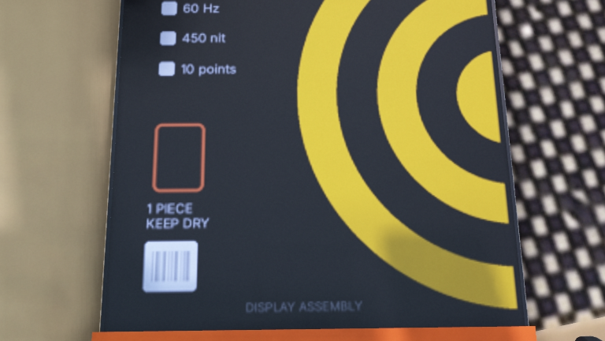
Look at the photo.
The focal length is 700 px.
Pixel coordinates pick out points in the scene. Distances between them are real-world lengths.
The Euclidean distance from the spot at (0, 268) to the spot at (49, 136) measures 32 millimeters.
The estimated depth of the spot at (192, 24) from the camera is 157 millimeters.
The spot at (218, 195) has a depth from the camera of 146 millimeters.
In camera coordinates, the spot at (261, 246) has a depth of 143 millimeters.
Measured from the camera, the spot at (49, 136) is 162 millimeters away.
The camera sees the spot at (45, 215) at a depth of 157 millimeters.
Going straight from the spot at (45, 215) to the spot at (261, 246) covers 51 millimeters.
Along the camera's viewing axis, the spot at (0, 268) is 153 millimeters out.
